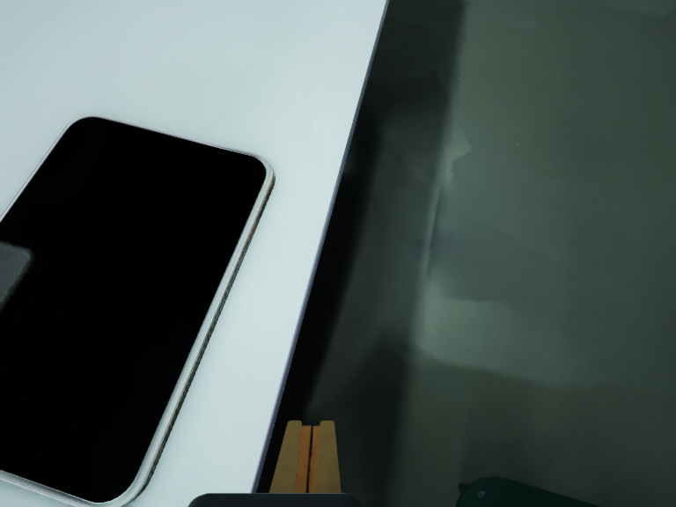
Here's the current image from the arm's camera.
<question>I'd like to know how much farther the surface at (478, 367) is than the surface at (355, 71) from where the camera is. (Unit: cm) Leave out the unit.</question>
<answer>62.4</answer>
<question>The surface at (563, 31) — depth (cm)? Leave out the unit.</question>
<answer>146.0</answer>
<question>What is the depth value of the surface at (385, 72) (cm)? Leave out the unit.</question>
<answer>136.1</answer>
